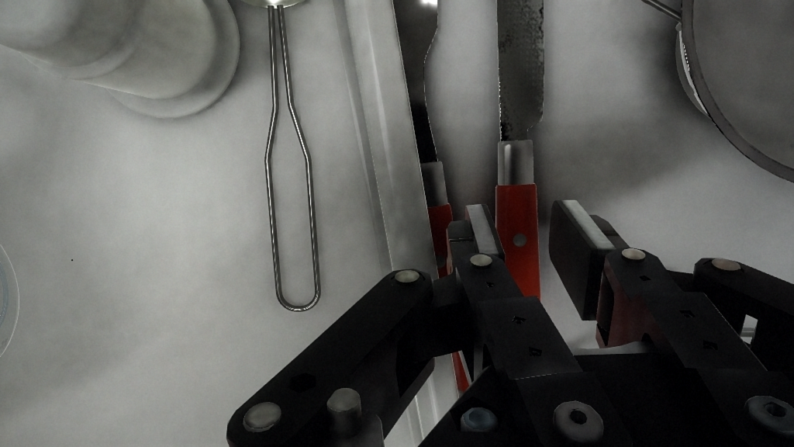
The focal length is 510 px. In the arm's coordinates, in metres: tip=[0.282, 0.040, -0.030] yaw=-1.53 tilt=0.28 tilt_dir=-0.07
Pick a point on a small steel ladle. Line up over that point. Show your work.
Small steel ladle: pixel (277, 4)
Spot straight below the gripper: (509, 226)
Gap right in the picture ~ -0.075 m
Gap up in the picture ~ 0.078 m
Picture right, in the arm's axes = (cos(yaw), sin(yaw)) = (cos(-1.53), sin(-1.53)) = (0.041, -0.999)
Picture up, in the arm's axes = (-sin(yaw), cos(yaw)) = (0.999, 0.041)
Move = gap right * picture right + gap up * picture up = -0.075 * (0.041, -0.999) + 0.078 * (0.999, 0.041) = (0.075, 0.078) m
Goal = tip + move = (0.282, 0.040) + (0.075, 0.078) = (0.357, 0.118) m
Distance to move = sqrt(0.075**2 + 0.078**2) = 0.108 m
Lined up before the move (within 0.02 m)? 0.108 >= 0.02, so no
